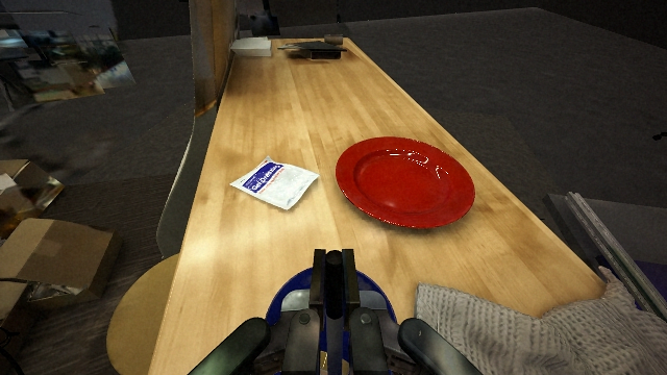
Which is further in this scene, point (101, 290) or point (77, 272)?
point (101, 290)

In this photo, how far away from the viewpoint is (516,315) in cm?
25.9

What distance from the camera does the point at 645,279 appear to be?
44.5cm

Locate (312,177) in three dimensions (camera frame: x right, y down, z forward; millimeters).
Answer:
(-41, -19, 465)

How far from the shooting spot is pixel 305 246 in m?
0.371

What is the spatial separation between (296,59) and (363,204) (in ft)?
2.876

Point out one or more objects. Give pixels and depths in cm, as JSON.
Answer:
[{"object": "carton", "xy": [90, 254], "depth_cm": 118.9}, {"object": "red plate", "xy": [394, 163], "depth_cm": 52.3}]

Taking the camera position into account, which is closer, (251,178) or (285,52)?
(251,178)

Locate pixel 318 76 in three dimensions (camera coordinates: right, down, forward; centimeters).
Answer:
(-5.6, -41.3, 89.8)

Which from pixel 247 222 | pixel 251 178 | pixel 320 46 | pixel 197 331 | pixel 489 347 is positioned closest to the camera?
pixel 489 347

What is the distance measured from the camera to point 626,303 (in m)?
0.302

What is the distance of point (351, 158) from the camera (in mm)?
504

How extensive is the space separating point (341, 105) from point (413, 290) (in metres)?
0.562

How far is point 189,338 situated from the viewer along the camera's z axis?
27.8 centimetres

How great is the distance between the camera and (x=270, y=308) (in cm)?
16.2

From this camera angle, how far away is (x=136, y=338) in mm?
556

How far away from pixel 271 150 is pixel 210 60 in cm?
37.1
